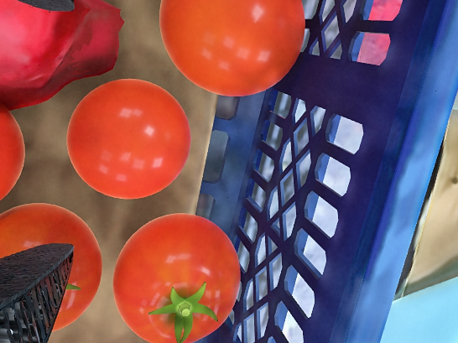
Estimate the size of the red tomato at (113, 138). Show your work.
Physical size ≈ 5.7 cm
Opposite edges: (67, 138), (191, 138)
Size in pixels = 191 − 67 = 124 px
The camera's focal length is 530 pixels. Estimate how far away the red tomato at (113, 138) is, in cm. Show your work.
Depth = focal length × physical size / size in pixels = 530 × 5.7 / 124 = 24.4 cm
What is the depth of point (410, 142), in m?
0.175
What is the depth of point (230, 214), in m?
0.323
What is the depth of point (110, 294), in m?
0.307
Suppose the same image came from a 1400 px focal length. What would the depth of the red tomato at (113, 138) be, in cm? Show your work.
Depth = focal length × physical size / size in pixels = 1400 × 5.7 / 124 = 64.4 cm
